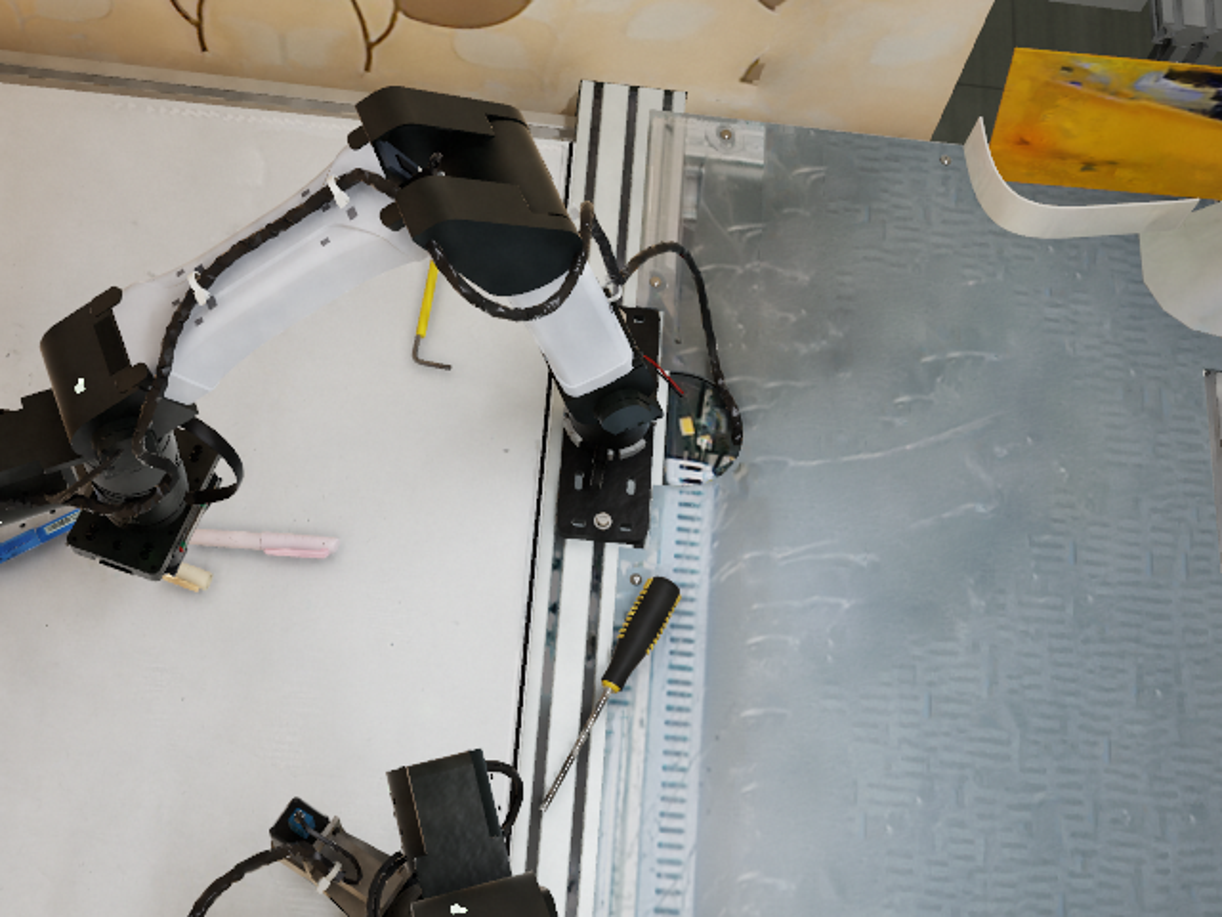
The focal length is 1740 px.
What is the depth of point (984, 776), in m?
1.262
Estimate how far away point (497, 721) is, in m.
1.248
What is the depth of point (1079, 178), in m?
1.475
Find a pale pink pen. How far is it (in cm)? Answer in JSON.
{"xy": [251, 539], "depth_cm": 127.2}
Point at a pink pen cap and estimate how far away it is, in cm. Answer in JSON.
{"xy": [298, 547], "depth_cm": 127.4}
